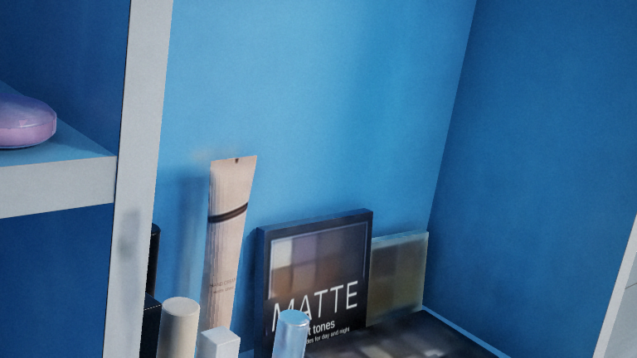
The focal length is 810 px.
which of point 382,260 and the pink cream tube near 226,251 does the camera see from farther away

Point 382,260 is deeper.

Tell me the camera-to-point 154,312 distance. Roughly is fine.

Roughly 36 cm from the viewpoint.

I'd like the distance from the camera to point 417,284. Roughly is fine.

Looks like 61 cm.

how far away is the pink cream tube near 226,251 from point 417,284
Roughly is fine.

~21 cm

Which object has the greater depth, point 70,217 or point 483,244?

I think point 483,244.

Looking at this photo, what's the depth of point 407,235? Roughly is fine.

59 cm, roughly.

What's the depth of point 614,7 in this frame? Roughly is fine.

50 cm.

